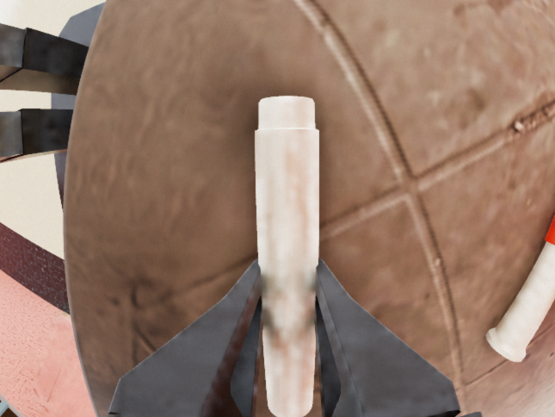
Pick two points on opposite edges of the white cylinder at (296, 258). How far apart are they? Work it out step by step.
Actual size: about 2.2 cm
Opposite edges: (258, 258), (318, 258)
Size in the image = 318 - 258 = 60 px
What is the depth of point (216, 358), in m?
0.05
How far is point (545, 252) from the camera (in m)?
0.12
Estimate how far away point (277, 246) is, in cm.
9.3
